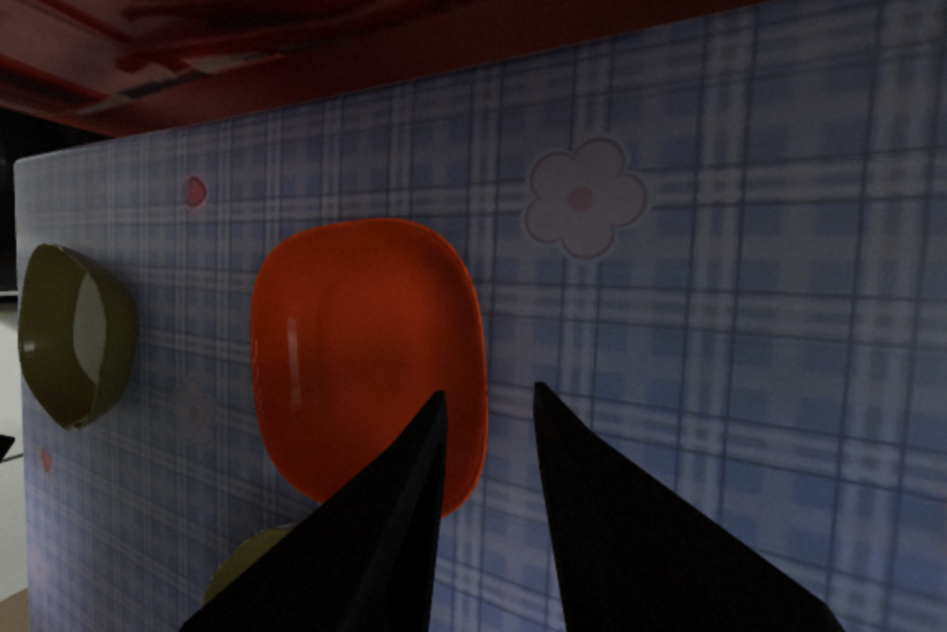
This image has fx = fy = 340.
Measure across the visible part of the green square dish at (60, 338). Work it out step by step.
Real size ~ 14.9 cm
Edge pixels: (66, 430), (88, 255)
Size in the image = sqrt((88 - 66)**2 + (430 - 255)**2) = 176 px
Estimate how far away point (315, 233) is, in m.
0.179
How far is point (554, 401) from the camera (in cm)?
9.2
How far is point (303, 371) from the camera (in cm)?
21.4
